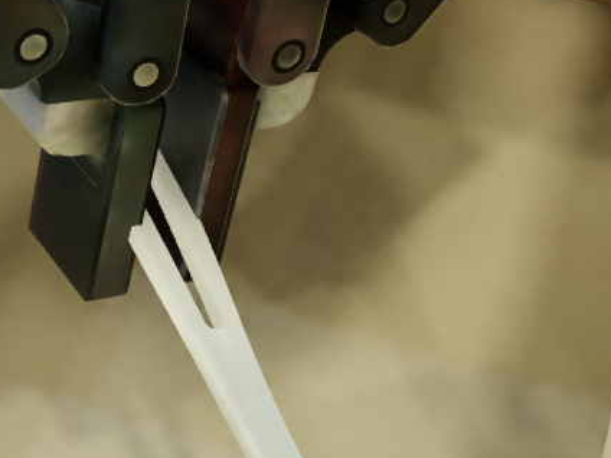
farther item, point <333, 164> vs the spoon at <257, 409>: point <333, 164>
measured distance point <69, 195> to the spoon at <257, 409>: 4.6 cm
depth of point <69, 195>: 28.3 cm
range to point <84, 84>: 26.1 cm
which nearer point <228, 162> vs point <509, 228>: point <228, 162>
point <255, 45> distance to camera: 26.8 cm
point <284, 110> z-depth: 28.6 cm
